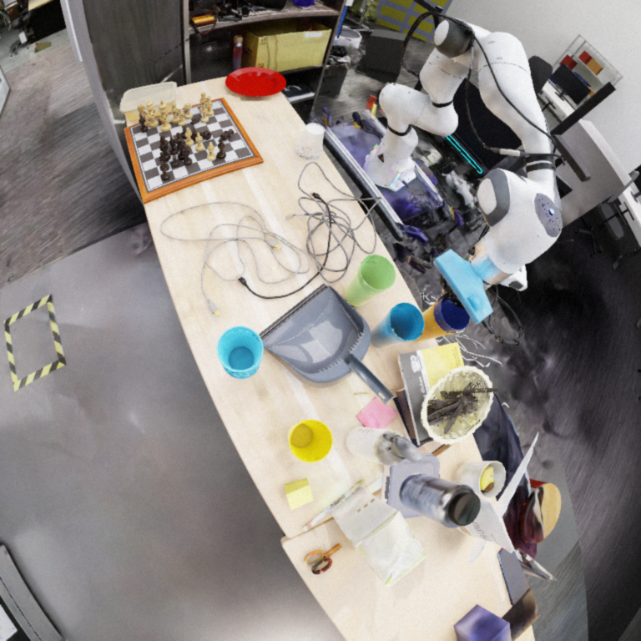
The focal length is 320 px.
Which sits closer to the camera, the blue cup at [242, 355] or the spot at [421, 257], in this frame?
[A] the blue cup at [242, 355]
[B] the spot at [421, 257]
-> A
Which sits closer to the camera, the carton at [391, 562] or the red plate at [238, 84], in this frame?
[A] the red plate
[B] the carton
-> B
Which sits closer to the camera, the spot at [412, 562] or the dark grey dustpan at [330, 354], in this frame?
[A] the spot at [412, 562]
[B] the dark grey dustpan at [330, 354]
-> A
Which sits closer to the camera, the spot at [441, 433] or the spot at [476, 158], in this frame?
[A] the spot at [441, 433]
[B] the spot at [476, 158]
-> A
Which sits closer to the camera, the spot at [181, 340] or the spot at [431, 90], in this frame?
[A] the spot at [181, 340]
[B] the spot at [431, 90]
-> B
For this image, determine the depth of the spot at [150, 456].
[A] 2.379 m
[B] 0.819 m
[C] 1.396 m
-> C
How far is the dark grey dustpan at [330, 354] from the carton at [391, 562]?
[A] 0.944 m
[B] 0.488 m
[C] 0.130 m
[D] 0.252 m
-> B
